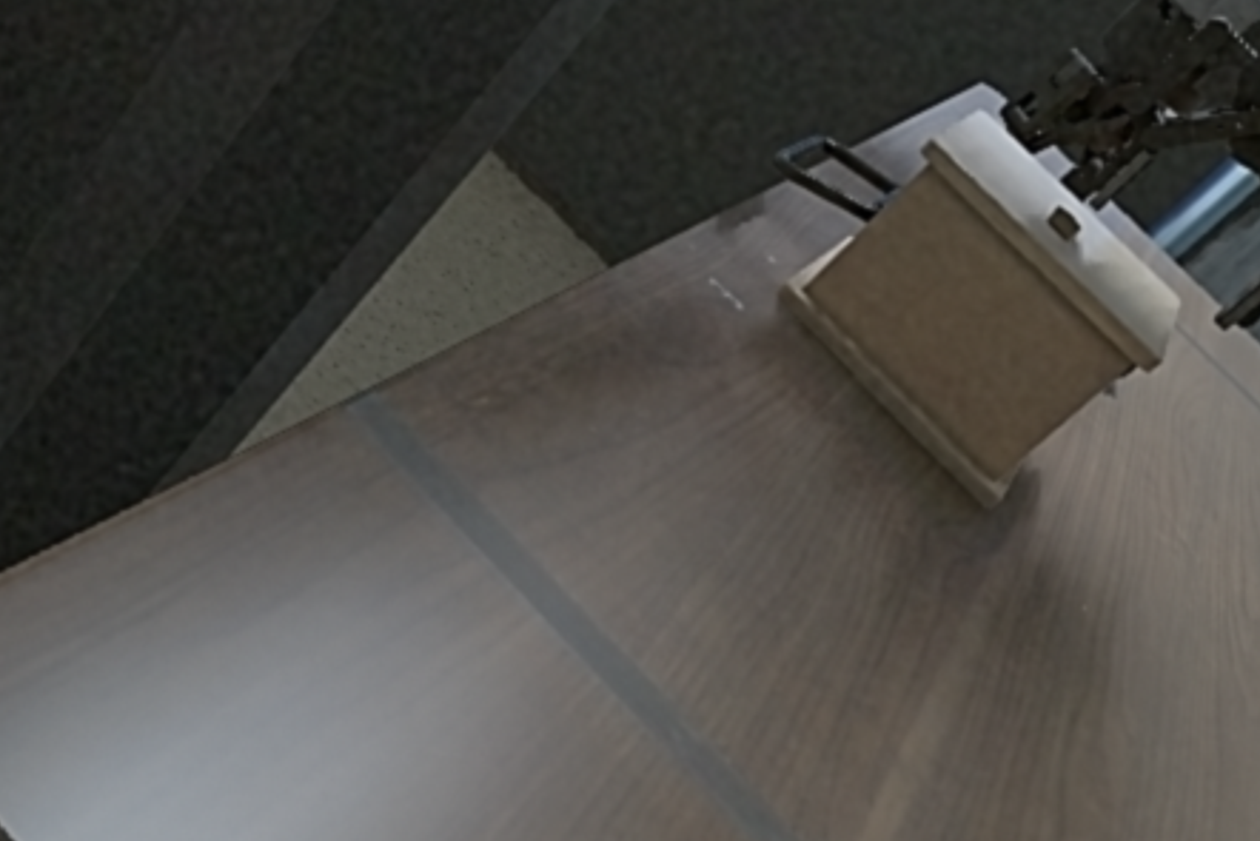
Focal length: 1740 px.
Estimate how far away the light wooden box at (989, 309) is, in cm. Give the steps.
Real span ~ 13.4 cm
Edge pixels: (885, 205), (1084, 404)
Span in the image = sqrt((1084 - 885)**2 + (404 - 205)**2) = 281 px
Depth = focal length * real span / span in the image = 1740 * 13.4 / 281 = 83.0 cm
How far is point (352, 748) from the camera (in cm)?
44.5
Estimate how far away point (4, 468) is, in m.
1.578
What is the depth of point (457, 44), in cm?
130.2
